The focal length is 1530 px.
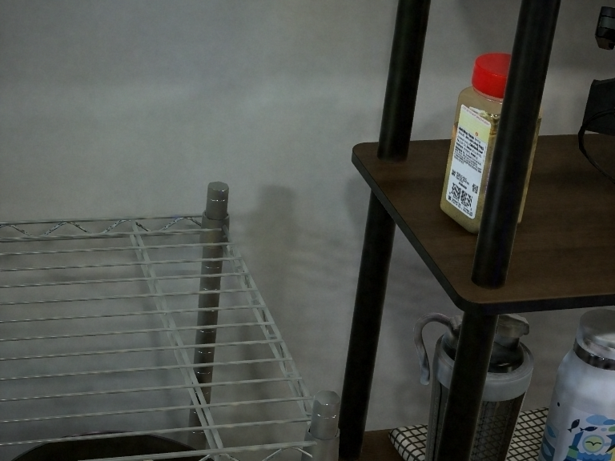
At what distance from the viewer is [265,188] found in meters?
1.588

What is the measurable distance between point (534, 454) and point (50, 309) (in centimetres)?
53.2

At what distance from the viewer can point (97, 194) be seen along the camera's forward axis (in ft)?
5.035

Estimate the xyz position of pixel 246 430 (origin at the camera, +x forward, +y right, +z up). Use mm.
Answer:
(1726, -69, -226)

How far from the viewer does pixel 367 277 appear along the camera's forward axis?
1500 mm

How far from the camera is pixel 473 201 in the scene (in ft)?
4.315

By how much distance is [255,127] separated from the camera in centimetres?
155.2

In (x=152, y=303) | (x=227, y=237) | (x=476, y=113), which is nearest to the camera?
(x=476, y=113)

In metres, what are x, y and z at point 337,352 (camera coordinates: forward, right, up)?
(1.713, 0.034, -0.137)

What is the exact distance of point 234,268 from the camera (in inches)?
58.69

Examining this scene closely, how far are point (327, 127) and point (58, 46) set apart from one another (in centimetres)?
29.3

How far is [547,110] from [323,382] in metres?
0.393

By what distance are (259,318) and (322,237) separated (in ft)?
0.804

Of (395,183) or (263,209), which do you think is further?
(263,209)

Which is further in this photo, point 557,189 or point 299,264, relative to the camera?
point 299,264

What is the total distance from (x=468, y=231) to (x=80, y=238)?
1.326ft

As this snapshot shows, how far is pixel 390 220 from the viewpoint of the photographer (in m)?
1.469

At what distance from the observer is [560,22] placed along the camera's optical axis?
1600mm

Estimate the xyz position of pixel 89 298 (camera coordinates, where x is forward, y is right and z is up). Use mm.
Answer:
(1370, -195, -61)

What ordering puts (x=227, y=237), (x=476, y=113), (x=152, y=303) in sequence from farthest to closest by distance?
(x=152, y=303) → (x=227, y=237) → (x=476, y=113)

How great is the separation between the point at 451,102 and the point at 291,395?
0.381m

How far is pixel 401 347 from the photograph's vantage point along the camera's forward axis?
1736mm

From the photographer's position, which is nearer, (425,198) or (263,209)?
(425,198)
